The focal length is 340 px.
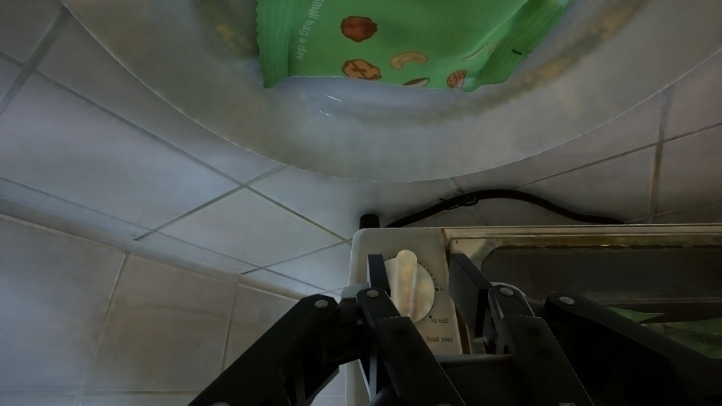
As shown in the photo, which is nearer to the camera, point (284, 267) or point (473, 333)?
point (473, 333)

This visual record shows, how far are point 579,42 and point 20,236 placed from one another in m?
0.346

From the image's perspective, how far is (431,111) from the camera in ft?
0.502

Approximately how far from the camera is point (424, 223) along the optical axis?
0.902 feet

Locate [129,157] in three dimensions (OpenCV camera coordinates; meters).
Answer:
(-0.132, -0.026, 0.194)

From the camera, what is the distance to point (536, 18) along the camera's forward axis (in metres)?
0.112

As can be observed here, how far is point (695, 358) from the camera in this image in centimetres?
8.9

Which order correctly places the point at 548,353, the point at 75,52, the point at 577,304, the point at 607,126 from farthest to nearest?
the point at 607,126 → the point at 75,52 → the point at 577,304 → the point at 548,353

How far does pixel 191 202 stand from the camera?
0.783 feet

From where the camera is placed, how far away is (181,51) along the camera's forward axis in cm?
11.6

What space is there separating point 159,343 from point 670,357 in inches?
13.07

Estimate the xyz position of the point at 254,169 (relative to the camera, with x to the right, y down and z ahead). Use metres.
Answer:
(-0.065, -0.020, 0.207)

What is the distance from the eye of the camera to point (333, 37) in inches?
4.32

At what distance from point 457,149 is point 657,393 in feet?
0.365

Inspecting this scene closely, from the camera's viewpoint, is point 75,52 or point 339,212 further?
point 339,212

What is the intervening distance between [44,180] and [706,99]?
1.215 ft

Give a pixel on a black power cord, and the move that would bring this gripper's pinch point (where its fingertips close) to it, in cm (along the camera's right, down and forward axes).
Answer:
(468, 197), offset (4.5, -3.8, 6.0)

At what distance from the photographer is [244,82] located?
0.130m
